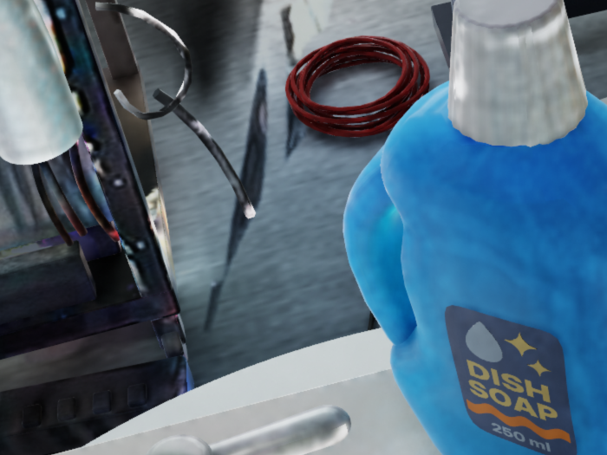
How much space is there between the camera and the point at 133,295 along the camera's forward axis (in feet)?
6.37

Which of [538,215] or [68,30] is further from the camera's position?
[68,30]

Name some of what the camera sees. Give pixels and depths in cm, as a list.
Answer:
- blue soap bottle [544, 359]: 27.3 cm

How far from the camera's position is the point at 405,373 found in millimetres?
311

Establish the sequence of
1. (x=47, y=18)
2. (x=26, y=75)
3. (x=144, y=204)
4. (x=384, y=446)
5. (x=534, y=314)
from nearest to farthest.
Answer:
(x=534, y=314), (x=26, y=75), (x=384, y=446), (x=47, y=18), (x=144, y=204)

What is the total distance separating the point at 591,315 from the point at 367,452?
0.10m

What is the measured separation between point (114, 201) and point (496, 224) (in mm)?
1588

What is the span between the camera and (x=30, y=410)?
6.451ft

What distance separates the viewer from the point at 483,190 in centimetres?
25.5

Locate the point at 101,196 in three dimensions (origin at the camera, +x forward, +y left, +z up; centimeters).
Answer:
(190.9, 27.2, 4.2)

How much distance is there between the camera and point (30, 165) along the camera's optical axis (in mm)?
1857

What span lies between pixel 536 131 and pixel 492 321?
1.66 inches

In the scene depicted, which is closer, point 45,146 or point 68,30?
point 45,146

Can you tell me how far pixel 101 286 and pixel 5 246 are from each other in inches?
5.60

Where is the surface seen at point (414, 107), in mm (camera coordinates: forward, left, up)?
(274, -21, 23)

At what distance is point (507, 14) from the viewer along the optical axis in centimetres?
24.2

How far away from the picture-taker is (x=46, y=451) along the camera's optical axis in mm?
1977

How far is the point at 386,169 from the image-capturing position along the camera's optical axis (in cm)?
27.2
